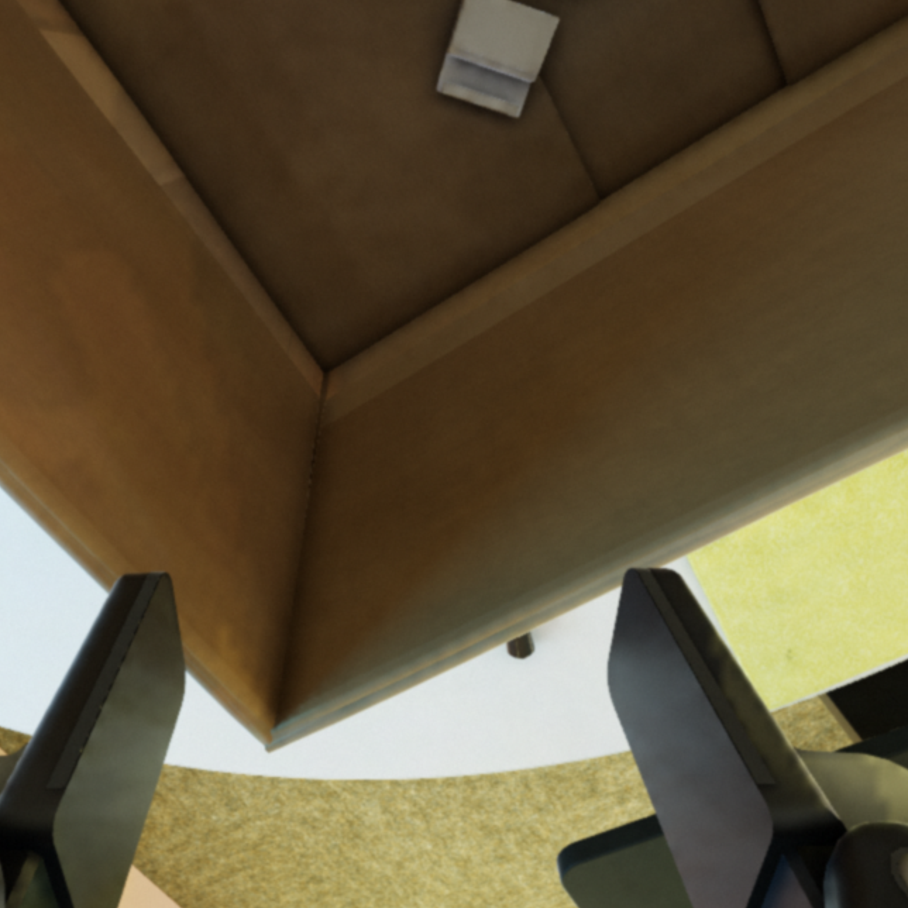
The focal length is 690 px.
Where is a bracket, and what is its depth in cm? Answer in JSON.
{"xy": [506, 44], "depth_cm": 31.6}
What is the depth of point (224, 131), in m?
0.35
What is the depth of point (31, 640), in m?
0.50
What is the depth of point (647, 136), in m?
0.35
